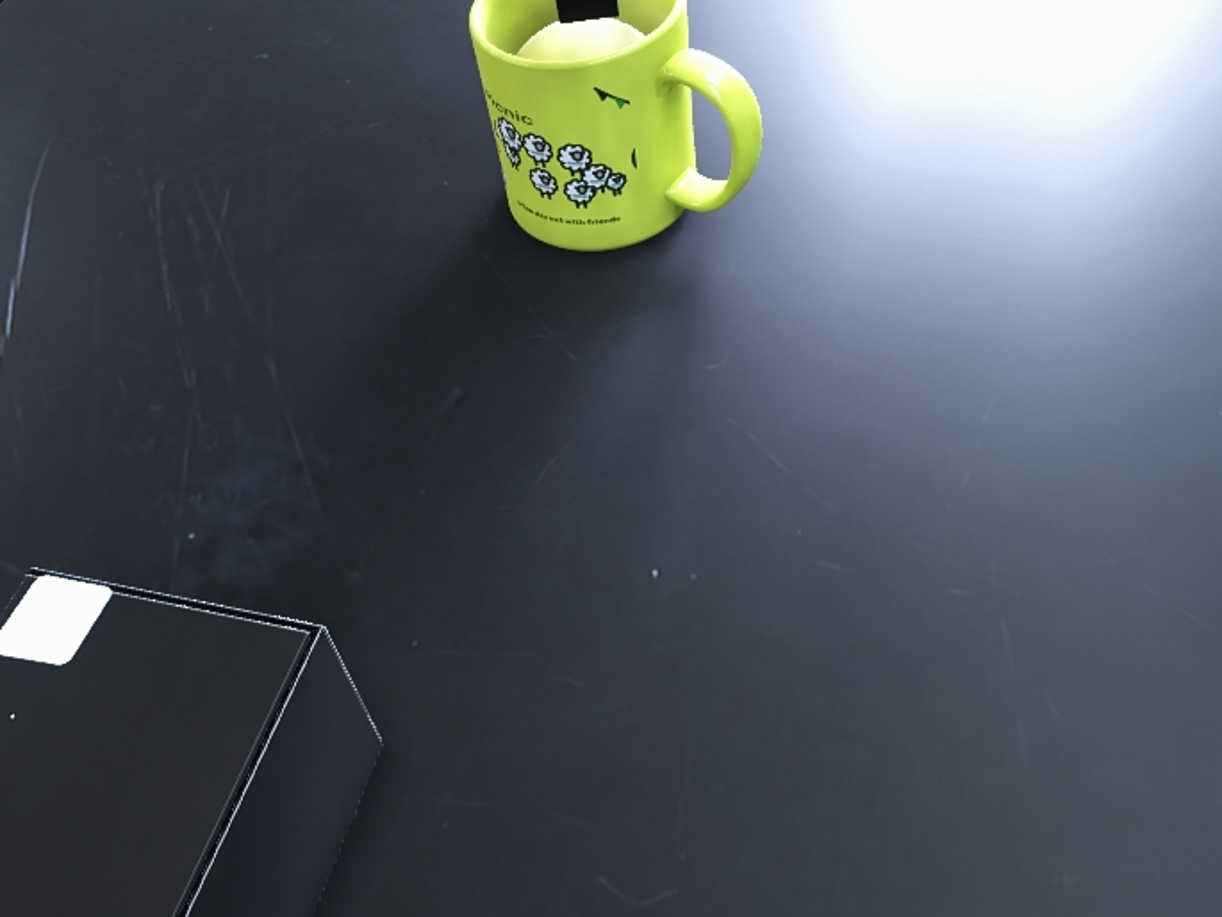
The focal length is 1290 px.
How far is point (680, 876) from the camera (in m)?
0.370
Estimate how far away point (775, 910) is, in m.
0.359
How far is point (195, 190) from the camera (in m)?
0.627
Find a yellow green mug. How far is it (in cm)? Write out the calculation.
Location: (584, 129)
Endpoints: (492, 121), (731, 67)
Span in pixels = √((731 − 492)² + (121 − 67)²) = 245 px
True span ≈ 9.9 cm
Distance from the camera = focal length × true span / span in pixels = 1290 × 9.9 / 245 = 52.1 cm
